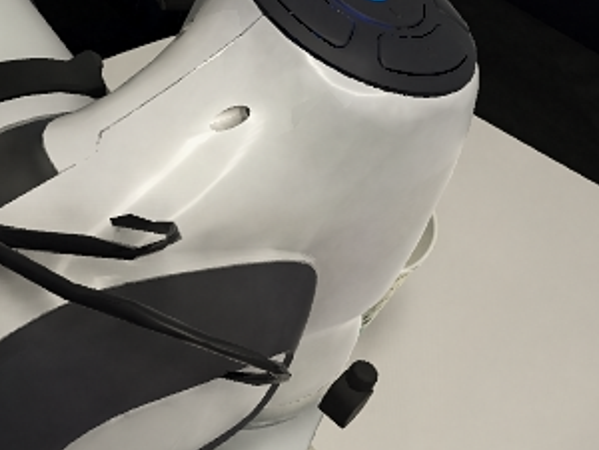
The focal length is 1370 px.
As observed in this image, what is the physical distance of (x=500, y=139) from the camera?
1027mm

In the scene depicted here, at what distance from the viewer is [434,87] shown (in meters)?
0.339

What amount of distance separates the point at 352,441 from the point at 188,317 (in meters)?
0.536

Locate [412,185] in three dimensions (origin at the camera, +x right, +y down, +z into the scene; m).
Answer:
(0.029, -0.010, 0.356)

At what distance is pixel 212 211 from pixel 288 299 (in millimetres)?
35

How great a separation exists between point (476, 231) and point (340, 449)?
210mm

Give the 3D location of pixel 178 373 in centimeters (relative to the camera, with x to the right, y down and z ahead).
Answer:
(-2.8, 3.5, 32.0)

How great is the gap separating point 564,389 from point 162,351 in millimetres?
628

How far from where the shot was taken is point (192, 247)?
1.062 ft

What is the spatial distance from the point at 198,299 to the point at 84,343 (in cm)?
3.2

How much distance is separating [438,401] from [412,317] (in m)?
0.063

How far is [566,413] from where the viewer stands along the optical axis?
2.936ft

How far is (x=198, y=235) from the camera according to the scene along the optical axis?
1.061ft

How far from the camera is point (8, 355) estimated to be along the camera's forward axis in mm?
303

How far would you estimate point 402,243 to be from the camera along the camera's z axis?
377 millimetres

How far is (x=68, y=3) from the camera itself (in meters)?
2.005

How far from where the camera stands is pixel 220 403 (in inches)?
13.68

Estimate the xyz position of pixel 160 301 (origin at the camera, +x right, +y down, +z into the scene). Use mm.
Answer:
(-32, 18, 317)
